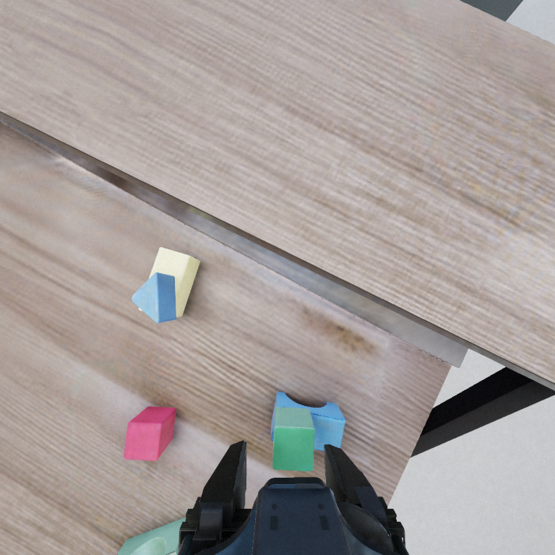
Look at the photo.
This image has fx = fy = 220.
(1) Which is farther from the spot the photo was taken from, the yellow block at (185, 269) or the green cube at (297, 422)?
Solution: The yellow block
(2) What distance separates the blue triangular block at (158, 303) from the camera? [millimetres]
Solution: Approximately 166 mm
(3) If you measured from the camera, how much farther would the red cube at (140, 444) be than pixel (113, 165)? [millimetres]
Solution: Approximately 86 mm
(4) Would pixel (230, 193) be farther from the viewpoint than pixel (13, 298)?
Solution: Nope
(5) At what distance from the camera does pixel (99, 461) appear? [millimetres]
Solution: Approximately 212 mm
